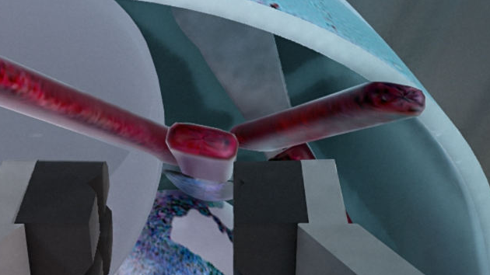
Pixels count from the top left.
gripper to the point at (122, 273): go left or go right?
left
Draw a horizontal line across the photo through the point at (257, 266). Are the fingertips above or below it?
above
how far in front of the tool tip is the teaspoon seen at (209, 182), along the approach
8.3 cm
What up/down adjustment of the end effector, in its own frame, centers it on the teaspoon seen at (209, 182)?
5.5 cm down
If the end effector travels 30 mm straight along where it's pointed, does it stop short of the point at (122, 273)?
yes
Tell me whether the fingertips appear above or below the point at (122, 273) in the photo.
above
